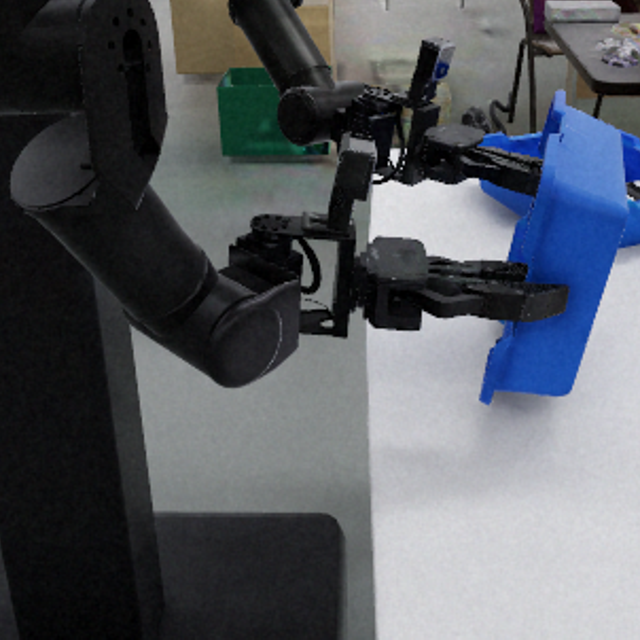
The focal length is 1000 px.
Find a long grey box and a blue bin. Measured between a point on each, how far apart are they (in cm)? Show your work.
Long grey box: at (566, 7), depth ≈ 263.9 cm
Blue bin: at (573, 149), depth ≈ 93.1 cm
Difference across the image ≈ 72.0 cm
Depth difference = 263.9 - 93.1 = 170.8 cm
Total distance = √(difference across the image² + depth difference²) = √(72.0² + 170.8²) = 185.4 cm
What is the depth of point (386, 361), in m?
1.064
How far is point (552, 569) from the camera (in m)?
0.768
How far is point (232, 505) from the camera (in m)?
2.062
